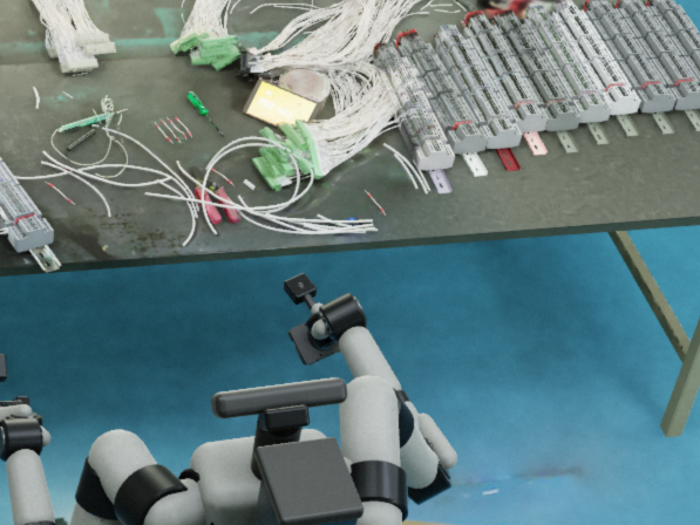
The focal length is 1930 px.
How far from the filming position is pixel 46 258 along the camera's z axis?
11.192ft

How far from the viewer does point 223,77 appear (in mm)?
3874

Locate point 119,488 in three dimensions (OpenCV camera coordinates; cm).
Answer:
(-31.2, 30.5, 259.8)

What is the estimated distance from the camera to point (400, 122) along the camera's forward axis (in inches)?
149.65

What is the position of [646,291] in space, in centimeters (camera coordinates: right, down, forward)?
(66.6, 6.5, 435.6)

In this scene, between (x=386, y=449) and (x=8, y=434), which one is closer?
(x=386, y=449)

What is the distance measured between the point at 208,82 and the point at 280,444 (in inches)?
59.71

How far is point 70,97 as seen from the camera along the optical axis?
376.0 centimetres

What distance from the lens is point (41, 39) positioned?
3891 mm

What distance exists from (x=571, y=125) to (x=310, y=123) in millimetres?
541

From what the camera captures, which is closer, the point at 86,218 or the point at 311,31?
the point at 86,218

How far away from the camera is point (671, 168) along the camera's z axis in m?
3.86

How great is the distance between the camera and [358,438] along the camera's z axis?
8.772 ft

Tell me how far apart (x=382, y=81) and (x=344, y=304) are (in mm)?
937

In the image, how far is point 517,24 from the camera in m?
4.07

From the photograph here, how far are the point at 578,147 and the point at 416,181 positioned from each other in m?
0.37

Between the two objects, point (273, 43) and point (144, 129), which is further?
point (273, 43)
